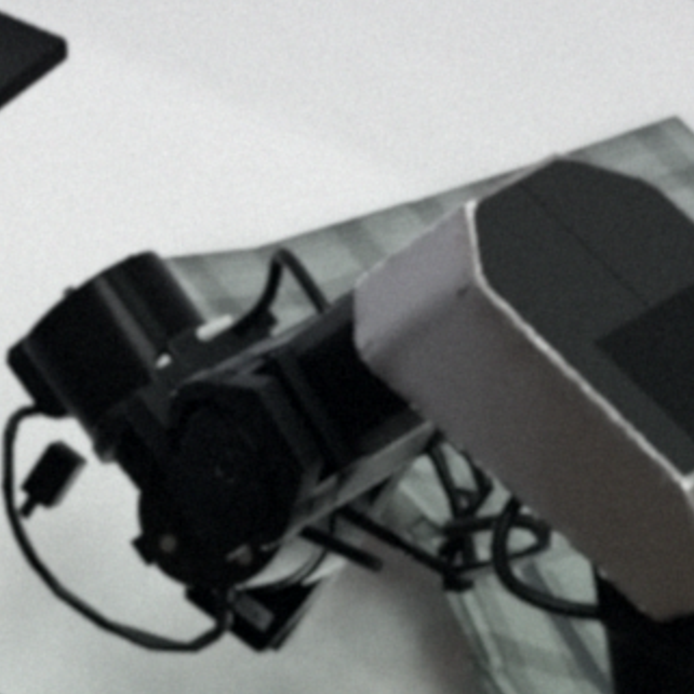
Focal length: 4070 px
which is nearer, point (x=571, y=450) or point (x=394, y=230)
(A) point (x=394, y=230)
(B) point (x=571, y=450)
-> (B)
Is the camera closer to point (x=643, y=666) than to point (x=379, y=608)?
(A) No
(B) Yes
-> (B)
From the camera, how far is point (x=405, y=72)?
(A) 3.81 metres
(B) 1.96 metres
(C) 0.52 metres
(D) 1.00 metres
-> (B)
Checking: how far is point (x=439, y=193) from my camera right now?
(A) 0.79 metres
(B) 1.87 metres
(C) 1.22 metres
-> (B)
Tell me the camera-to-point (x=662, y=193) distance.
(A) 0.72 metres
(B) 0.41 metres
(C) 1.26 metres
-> (C)
